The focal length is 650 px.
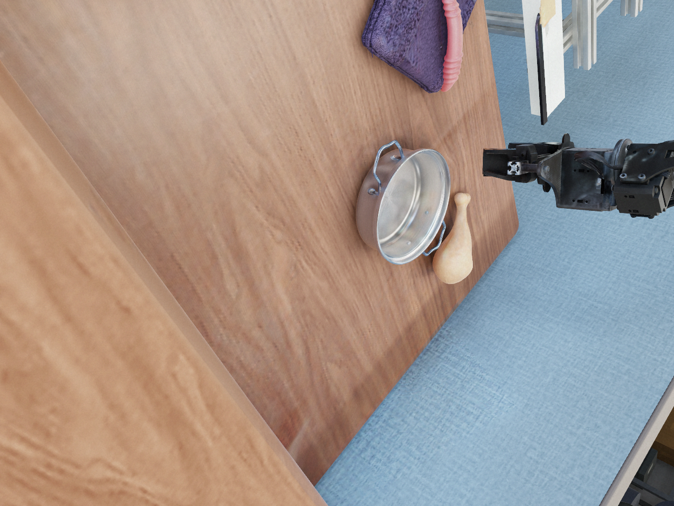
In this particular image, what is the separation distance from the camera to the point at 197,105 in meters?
0.38

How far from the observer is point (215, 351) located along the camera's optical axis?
458 millimetres

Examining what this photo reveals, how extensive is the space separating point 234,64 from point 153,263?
0.426ft

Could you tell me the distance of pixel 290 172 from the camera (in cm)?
45.4

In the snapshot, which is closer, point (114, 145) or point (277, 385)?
point (114, 145)

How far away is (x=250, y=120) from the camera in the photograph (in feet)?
1.35

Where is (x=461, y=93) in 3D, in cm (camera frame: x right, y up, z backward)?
(11.1, 14.4, -58.0)

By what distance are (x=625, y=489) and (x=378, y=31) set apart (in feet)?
1.50

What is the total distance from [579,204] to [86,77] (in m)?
0.37

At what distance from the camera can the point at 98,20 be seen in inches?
12.61

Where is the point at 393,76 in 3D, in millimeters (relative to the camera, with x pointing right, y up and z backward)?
(44, 137, -502)

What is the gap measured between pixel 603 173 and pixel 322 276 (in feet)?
0.76

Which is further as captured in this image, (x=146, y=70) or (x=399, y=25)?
(x=399, y=25)

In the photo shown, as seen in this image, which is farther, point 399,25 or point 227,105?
point 399,25

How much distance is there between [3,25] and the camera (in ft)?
0.95

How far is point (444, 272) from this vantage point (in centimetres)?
61.1

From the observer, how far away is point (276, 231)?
0.46 m
